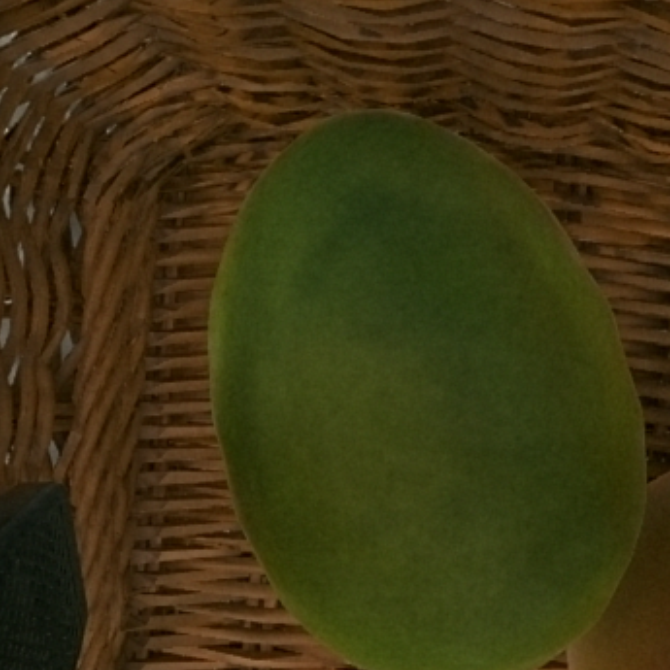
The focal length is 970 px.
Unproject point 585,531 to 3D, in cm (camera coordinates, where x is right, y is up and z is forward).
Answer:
(3.0, -2.4, 11.6)

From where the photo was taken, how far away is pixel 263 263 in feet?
0.402

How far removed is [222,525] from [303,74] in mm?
85

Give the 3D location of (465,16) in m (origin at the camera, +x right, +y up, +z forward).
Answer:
(0.020, 0.048, 0.145)

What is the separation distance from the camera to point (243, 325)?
0.405 ft

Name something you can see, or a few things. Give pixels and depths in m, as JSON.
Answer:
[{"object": "green fruit", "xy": [484, 500], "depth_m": 0.111}]

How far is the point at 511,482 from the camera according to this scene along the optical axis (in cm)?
11.1

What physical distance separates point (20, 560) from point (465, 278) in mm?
58

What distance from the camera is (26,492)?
4.46 inches

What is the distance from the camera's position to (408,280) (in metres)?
0.113

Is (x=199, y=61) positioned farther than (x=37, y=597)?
Yes

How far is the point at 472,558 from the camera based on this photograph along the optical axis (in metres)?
0.112

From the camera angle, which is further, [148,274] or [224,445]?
[148,274]

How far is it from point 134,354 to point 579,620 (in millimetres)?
95

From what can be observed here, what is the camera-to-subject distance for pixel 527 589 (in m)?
0.115

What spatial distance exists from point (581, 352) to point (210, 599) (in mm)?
102

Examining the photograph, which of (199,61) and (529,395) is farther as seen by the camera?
(199,61)

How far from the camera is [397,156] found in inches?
4.88
